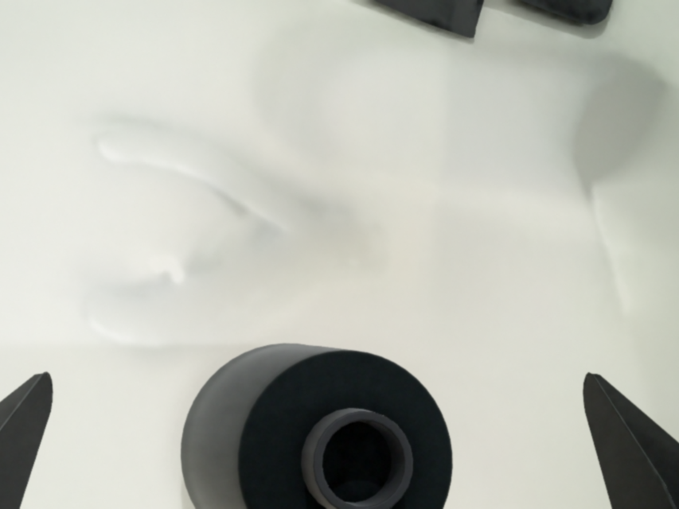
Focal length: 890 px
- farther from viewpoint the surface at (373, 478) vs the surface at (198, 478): the surface at (198, 478)
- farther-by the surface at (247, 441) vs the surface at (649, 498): 0.08 m
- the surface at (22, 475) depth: 0.13 m
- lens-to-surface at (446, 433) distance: 0.21 m
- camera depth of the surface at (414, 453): 0.20 m
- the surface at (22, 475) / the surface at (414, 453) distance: 0.10 m
